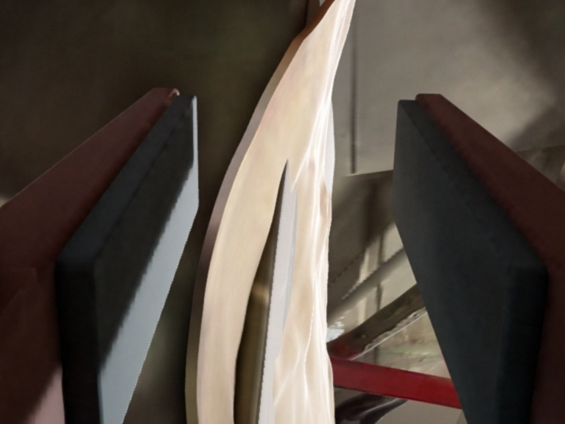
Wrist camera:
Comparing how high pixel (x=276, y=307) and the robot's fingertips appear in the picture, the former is lower.
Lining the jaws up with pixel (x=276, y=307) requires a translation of 0.4 centimeters left and 4.3 centimeters down.
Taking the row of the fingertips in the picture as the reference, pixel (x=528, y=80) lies above it.
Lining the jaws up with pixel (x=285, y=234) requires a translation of 0.2 centimeters left and 3.0 centimeters down.
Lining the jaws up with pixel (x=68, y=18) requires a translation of 5.4 centimeters left and 1.6 centimeters up.
